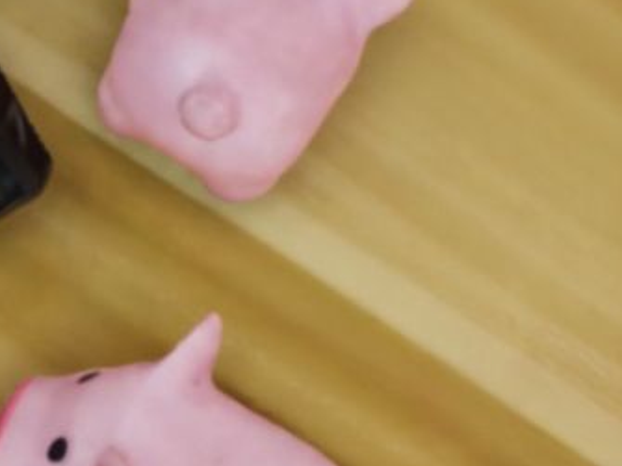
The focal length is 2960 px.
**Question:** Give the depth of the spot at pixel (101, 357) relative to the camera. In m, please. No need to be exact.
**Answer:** ~0.37 metres

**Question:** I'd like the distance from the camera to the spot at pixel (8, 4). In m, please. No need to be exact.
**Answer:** ~0.40 metres

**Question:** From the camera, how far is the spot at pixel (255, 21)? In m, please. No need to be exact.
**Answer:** ~0.38 metres

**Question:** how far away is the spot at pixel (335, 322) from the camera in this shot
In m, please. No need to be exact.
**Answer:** ~0.39 metres

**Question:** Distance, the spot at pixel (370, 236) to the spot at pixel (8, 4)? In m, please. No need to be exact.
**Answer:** ~0.06 metres

